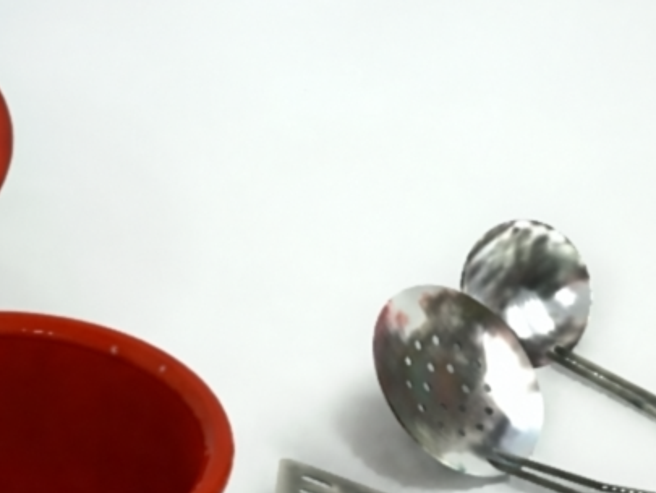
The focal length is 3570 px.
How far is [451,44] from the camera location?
95.9 centimetres

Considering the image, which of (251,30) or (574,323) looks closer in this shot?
(574,323)

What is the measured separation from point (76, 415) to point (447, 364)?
0.429 ft

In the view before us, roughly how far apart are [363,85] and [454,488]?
0.619ft

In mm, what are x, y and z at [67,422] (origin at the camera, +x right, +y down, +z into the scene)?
(-50, 34, 683)

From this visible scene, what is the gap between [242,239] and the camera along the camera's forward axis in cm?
86.6

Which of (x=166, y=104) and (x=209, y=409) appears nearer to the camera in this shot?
(x=209, y=409)

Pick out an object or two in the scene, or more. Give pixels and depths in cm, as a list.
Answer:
- small metal ladle (538, 294): 82.9 cm
- small steel skimmer (428, 318): 78.9 cm

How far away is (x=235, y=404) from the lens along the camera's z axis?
31.60 inches

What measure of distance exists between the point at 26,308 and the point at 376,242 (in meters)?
0.089

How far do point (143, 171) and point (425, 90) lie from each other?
0.086 m

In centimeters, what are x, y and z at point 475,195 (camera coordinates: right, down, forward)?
(3.7, -1.3, 88.8)

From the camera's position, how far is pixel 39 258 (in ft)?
2.809

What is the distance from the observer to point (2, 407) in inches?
26.94

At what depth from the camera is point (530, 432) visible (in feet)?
2.589

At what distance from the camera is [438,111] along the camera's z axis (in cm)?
92.6

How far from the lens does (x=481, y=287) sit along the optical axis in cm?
82.3
